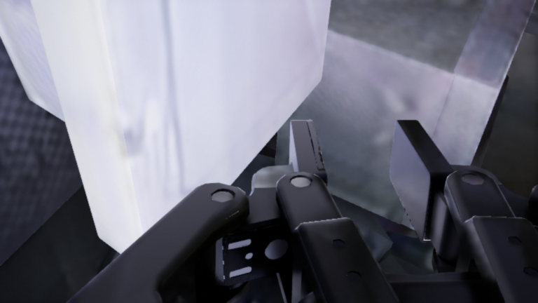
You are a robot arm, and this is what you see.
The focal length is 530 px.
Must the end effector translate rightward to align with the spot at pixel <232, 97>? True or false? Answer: false
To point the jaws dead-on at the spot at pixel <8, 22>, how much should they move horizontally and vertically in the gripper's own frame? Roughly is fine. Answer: The in-plane displacement from the gripper axis to the spot at pixel <8, 22> amounts to 0.26 m left and 0.04 m down.
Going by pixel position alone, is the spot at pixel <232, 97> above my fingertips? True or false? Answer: True.
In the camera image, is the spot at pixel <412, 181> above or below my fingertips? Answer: The spot at pixel <412, 181> appears below the fingertips in the camera image.
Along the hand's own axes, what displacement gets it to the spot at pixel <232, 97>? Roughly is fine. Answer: In the gripper's frame, the offset from the fingertips to the spot at pixel <232, 97> is 0.05 m left, 0.08 m down and 0.25 m forward.
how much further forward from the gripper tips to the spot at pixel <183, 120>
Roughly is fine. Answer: About 0.19 m, forward only.
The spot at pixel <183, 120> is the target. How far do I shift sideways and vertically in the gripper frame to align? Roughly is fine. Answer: The sideways and vertical offset from the gripper's axis to the spot at pixel <183, 120> is 0.08 m left and 0.07 m down.
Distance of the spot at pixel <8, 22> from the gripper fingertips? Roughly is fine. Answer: Close to 0.44 m.
